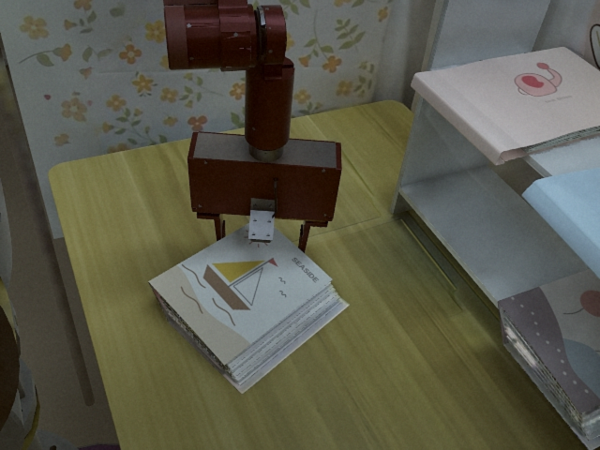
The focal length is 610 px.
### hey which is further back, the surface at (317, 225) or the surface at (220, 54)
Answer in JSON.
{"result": "surface at (317, 225)"}

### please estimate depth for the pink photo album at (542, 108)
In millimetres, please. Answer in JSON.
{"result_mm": 629}

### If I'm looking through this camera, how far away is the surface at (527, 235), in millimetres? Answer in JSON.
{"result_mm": 777}

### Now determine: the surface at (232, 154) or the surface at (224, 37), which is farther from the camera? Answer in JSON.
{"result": "surface at (232, 154)"}

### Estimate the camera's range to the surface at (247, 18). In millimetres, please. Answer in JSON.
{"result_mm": 516}

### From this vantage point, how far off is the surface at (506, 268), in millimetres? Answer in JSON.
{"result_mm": 731}

